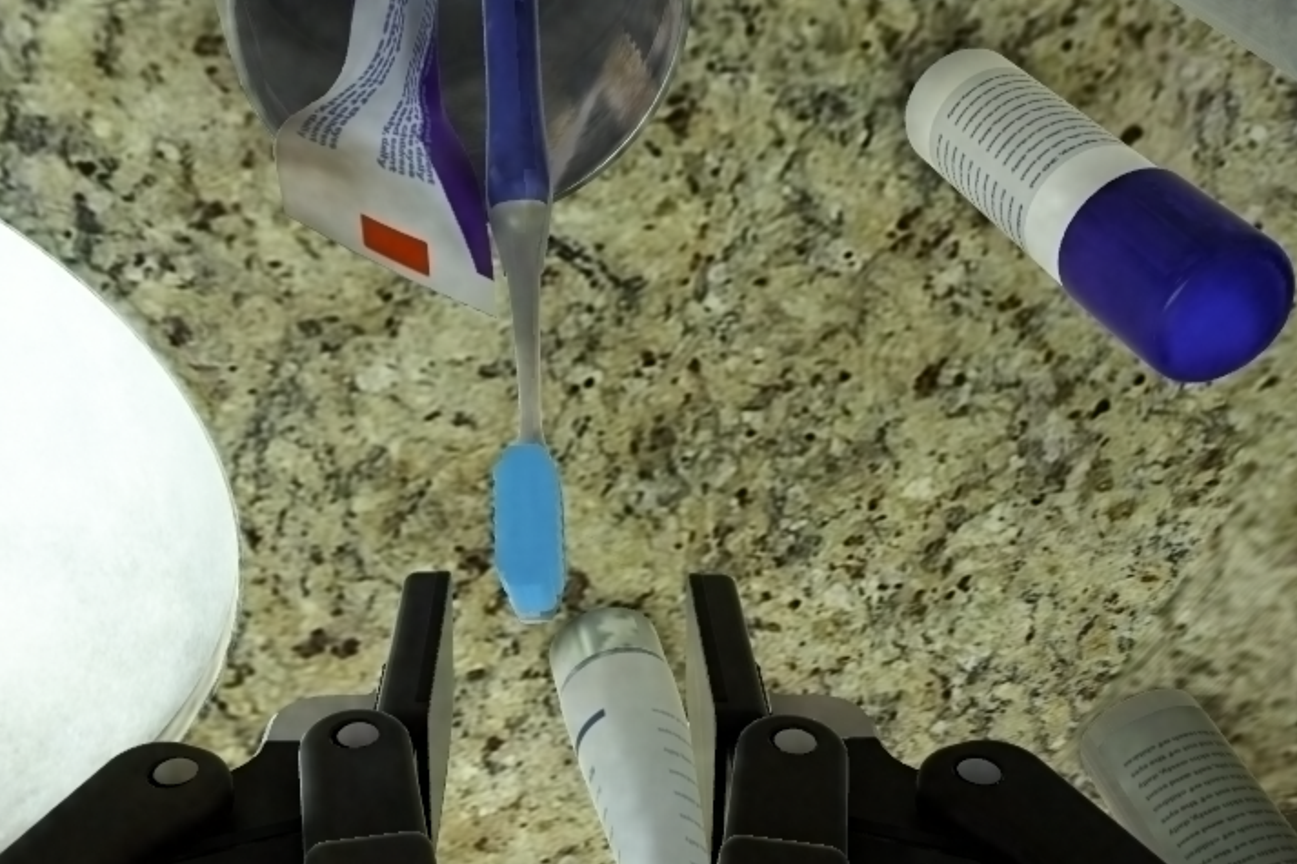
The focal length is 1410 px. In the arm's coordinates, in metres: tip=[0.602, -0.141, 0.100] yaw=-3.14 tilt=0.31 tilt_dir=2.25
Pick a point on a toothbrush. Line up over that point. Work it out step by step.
Toothbrush: pixel (513, 182)
Where the gripper would land: (537, 514)
Offset right in the picture ≈ 0.007 m
Offset up in the picture ≈ 0.028 m
Picture right, in the arm's axes = (cos(yaw), sin(yaw)) = (cos(-3.14), sin(-3.14)) = (-1.000, -0.002)
Picture up, in the arm's axes = (-sin(yaw), cos(yaw)) = (0.002, -1.000)
Move = offset right × picture right + offset up × picture up = 0.007 × (-1.000, -0.002) + 0.028 × (0.002, -1.000) = (-0.007, -0.028) m
New position = tip + move = (0.602, -0.141) + (-0.007, -0.028) = (0.595, -0.169) m
Length of the move = √((-0.007)² + (-0.028)²) = 0.029 m
Lined up before moving (within 0.02 m)? 0.029 ≥ 0.02, so no
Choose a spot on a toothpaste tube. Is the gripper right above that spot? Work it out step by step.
Toothpaste tube: pixel (337, 171)
Where the gripper would land: (537, 514)
Offset right in the picture ≈ -0.024 m
Offset up in the picture ≈ 0.036 m
Picture right, in the arm's axes = (cos(yaw), sin(yaw)) = (cos(-3.14), sin(-3.14)) = (-1.000, -0.002)
Picture up, in the arm's axes = (-sin(yaw), cos(yaw)) = (0.002, -1.000)
Move = offset right × picture right + offset up × picture up = -0.024 × (-1.000, -0.002) + 0.036 × (0.002, -1.000) = (0.024, -0.036) m
New position = tip + move = (0.602, -0.141) + (0.024, -0.036) = (0.626, -0.177) m
Length of the move = √(0.024² + (-0.036)²) = 0.043 m
Lined up (within 0.02 m)? 0.043 ≥ 0.02, so no
